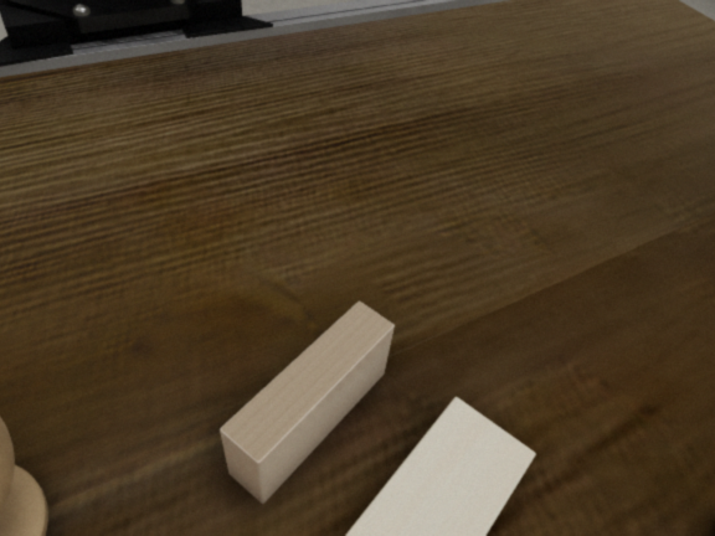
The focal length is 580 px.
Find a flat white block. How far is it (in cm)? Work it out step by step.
Location: (463, 482)
Edge pixels: (402, 463), (487, 531)
Apparent size = sqrt((487 - 402)**2 + (531 - 463)**2) = 109 px
True size ~ 3.0 cm
Distance from the camera = focal length * true size / apparent size = 580 * 3.0 / 109 = 16.0 cm
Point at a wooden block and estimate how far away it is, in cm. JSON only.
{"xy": [251, 439], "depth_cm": 15.4}
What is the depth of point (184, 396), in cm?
19.3
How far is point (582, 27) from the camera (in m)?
0.420
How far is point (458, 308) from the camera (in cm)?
23.2
